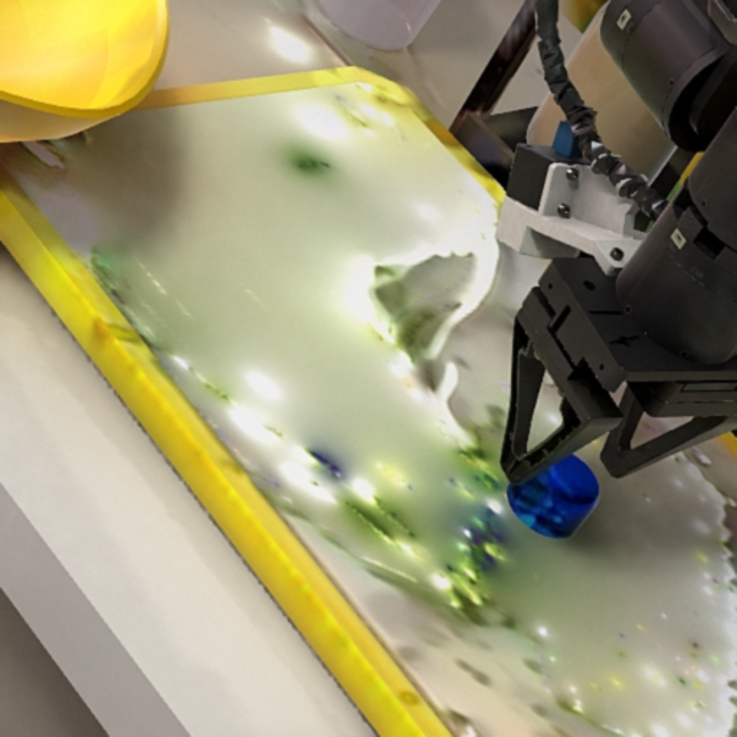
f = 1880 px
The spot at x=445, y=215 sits 0.976 meters from the camera.
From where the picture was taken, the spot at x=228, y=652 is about 0.728 meters away.
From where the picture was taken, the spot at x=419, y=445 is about 0.835 meters away.
